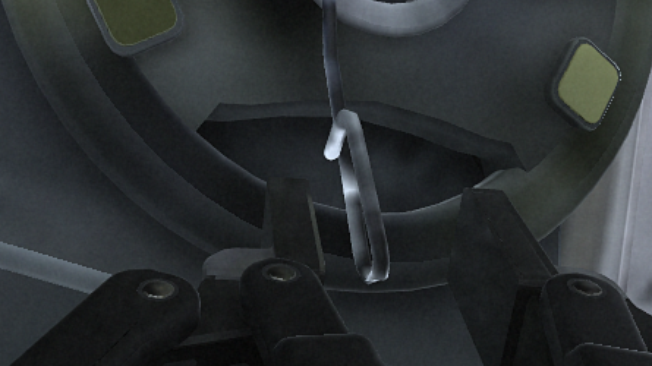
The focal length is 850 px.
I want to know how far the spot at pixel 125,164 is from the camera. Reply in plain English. The spot at pixel 125,164 sits 197 mm from the camera.
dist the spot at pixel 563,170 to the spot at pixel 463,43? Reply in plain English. Measured in 3D, the distance from the spot at pixel 563,170 to the spot at pixel 463,43 is 47 mm.
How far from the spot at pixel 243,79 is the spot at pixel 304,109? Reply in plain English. From the spot at pixel 304,109 to the spot at pixel 243,79 it is 20 mm.
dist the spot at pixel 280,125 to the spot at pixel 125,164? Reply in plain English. Going straight from the spot at pixel 280,125 to the spot at pixel 125,164 covers 57 mm.
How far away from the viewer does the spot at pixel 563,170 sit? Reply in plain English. By my estimate, the spot at pixel 563,170 is 255 mm from the camera.
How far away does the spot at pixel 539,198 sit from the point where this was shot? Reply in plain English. Looking through the camera, the spot at pixel 539,198 is about 249 mm away.
